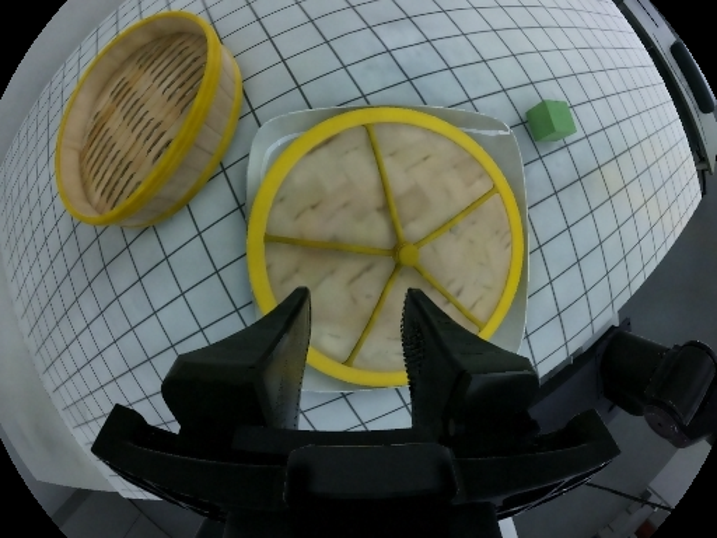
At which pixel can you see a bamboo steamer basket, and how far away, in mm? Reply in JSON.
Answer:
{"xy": [216, 114], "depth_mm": 174}

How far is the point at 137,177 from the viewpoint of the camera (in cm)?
18.6

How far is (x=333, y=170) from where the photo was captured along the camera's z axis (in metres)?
0.179

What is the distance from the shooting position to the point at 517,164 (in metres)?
0.198

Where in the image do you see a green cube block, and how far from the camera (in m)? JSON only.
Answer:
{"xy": [549, 126], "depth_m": 0.187}

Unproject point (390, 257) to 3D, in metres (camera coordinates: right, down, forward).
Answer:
(0.020, -0.008, 0.175)

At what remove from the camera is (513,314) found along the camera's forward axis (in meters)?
0.219

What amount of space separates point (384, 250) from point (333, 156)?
0.075 m

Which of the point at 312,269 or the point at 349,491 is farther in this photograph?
the point at 312,269

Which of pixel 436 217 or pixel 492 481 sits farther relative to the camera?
pixel 436 217

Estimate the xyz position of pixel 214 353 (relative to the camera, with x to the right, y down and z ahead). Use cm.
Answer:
(-3.2, 1.9, 5.3)

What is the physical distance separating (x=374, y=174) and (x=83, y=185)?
319 mm

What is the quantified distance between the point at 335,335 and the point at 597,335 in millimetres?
334

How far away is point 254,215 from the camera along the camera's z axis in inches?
7.22

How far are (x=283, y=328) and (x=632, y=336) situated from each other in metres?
0.383

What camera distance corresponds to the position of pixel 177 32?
0.165m

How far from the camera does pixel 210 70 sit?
14.4cm

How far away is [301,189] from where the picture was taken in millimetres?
181
